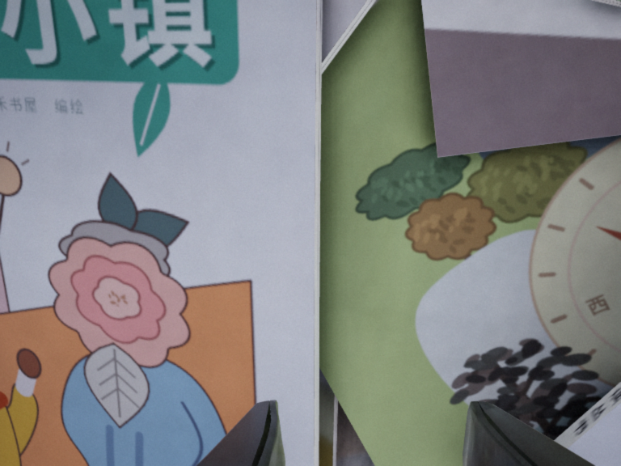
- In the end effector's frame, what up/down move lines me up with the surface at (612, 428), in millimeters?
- In the tool frame, the vertical correction needed to align with the surface at (612, 428) is 19 mm down.
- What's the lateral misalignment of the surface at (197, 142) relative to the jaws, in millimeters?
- Roughly 35 mm to the left for the surface at (197, 142).
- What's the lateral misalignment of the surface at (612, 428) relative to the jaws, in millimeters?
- Roughly 54 mm to the right for the surface at (612, 428).
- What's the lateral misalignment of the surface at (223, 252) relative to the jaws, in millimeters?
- Roughly 30 mm to the left for the surface at (223, 252).
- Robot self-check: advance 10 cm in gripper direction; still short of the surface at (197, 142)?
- nope
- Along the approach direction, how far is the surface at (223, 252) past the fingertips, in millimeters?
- Close to 55 mm.
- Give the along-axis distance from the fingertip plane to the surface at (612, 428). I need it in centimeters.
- Approximately 2.7 cm.
